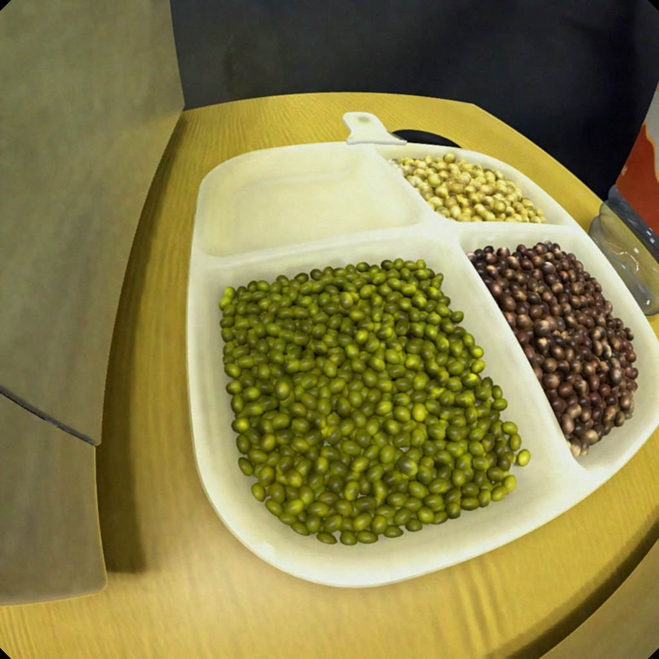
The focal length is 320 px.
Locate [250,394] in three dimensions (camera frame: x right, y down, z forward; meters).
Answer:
(-0.018, 0.015, 0.070)

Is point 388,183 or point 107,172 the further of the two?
point 388,183

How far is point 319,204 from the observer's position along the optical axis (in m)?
0.127

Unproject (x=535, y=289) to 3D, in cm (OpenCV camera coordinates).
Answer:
(7.1, -1.4, 9.3)

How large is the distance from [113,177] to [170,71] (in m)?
0.146

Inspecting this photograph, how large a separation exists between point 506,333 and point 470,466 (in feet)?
0.117

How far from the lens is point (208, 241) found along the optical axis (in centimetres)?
9.5

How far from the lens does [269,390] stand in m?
0.072

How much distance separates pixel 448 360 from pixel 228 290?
0.212ft

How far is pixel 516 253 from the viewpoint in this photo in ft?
0.331

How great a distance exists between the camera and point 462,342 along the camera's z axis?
0.273 ft

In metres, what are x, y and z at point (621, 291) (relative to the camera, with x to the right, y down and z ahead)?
(0.122, -0.016, 0.091)

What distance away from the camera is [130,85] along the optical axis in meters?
0.085

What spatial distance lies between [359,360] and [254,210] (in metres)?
0.085

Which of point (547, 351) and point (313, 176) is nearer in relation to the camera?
point (547, 351)

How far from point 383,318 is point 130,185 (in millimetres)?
103

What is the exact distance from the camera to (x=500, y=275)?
0.098m

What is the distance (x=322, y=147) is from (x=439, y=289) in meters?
0.092

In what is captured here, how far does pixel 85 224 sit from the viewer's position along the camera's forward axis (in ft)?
0.203

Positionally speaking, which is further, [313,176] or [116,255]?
[313,176]

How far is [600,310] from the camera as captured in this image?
0.089m
